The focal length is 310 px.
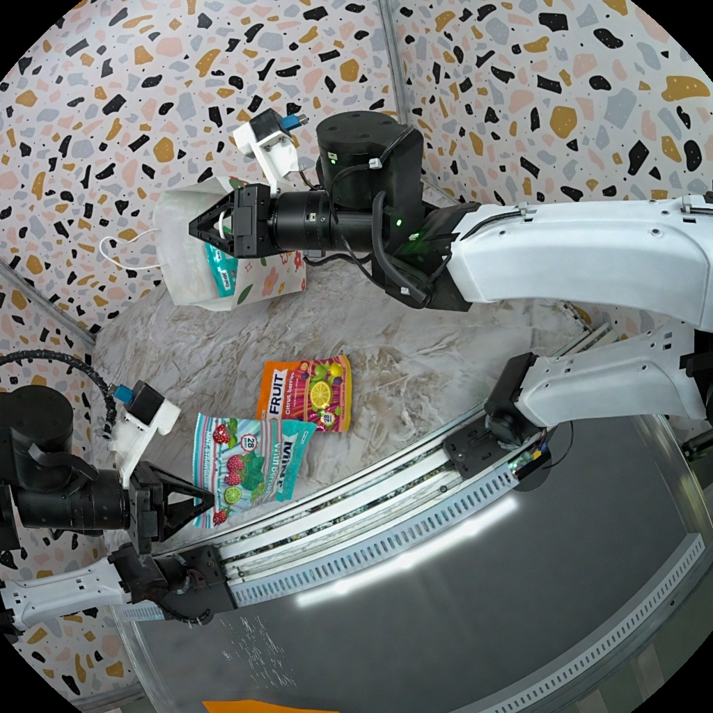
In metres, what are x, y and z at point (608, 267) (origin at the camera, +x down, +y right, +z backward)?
(-0.046, 0.130, -0.118)

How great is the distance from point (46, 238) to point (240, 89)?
0.63 m

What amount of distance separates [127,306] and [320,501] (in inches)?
33.72

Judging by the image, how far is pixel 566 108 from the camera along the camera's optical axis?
12.20 inches

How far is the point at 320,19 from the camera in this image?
40.7 cm

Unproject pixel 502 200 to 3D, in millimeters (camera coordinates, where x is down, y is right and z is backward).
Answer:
(-361, 338, -601)

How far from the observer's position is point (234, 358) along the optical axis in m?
0.59

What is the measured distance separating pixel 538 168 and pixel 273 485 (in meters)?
0.70

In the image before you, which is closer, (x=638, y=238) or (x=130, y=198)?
(x=638, y=238)

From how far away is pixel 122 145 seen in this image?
45.6 centimetres

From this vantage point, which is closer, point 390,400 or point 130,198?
point 390,400

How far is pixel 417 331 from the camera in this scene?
538mm

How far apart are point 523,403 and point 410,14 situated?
85.6cm

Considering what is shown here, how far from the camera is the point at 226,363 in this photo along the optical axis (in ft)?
1.93

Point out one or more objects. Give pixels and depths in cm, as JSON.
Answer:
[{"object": "teal snack bag", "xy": [262, 455], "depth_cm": 32.5}]

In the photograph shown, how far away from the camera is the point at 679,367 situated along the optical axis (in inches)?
4.50

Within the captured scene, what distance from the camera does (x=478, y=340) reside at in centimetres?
50.7

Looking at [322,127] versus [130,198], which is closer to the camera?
[322,127]
